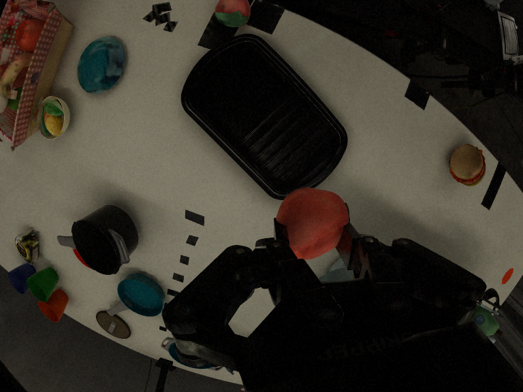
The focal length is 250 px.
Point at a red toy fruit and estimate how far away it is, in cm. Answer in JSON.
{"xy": [318, 213], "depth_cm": 14.2}
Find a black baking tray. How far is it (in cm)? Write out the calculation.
Position in the image: (247, 111)
Edges: (227, 154), (302, 79)
Size in pixels = sqrt((302 - 227)**2 + (154 - 79)**2) = 106 px
Actual size ~ 15.3 cm
Depth = focal length * actual size / size in pixels = 250 * 15.3 / 106 = 36.1 cm
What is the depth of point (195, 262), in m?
0.455
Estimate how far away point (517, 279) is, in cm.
52.1
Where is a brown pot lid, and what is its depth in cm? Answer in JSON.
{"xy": [116, 329], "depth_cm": 52.9}
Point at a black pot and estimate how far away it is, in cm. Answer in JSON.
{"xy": [114, 241], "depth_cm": 34.2}
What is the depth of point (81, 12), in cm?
28.5
